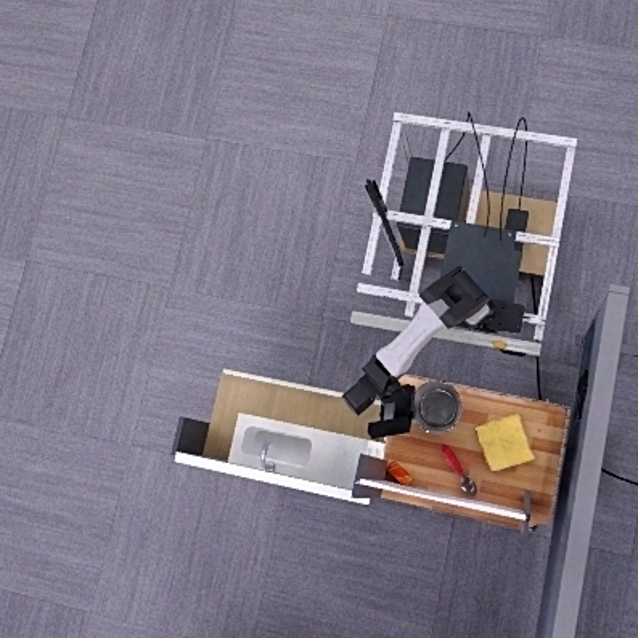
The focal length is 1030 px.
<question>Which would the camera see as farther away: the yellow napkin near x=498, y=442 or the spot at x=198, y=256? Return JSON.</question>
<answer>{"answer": "spot at x=198, y=256"}</answer>
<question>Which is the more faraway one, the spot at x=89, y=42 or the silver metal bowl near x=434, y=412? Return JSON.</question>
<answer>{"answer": "spot at x=89, y=42"}</answer>
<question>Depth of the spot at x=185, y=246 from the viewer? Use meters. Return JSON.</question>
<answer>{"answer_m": 3.28}</answer>
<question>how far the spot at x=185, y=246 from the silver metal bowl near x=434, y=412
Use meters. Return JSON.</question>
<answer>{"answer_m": 1.19}</answer>
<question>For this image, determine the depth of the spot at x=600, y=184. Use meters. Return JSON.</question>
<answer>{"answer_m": 3.08}</answer>
